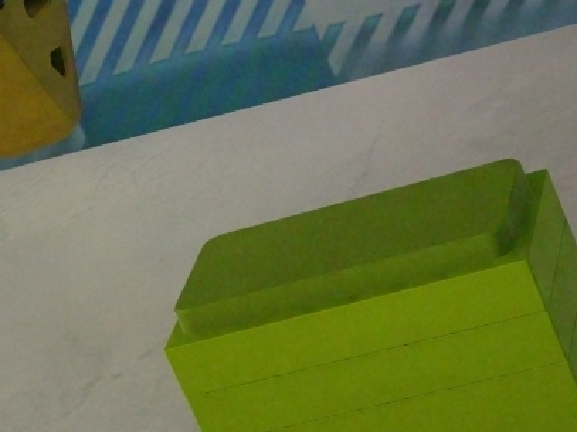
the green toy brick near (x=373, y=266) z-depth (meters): 0.388
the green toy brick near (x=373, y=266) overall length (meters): 0.066
